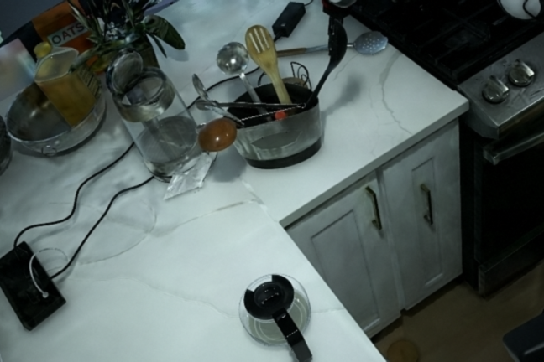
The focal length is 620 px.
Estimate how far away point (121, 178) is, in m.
1.51
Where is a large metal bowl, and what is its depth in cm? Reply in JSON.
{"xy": [54, 132], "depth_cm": 169.1}
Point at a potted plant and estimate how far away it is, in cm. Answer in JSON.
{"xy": [168, 34], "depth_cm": 159.4}
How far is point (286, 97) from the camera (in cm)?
133.9
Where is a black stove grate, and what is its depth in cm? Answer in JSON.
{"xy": [465, 67], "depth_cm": 138.8}
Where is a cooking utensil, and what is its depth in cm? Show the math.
Pixel: (378, 47)
Opposite edges: (356, 50), (384, 36)
Size in the image = √((384 − 356)² + (50 − 36)²) = 31 px
True size ≈ 8.1 cm
Depth = focal length × true size ÷ size in the image = 620 × 8.1 ÷ 31 = 162.0 cm
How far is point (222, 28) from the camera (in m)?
1.78
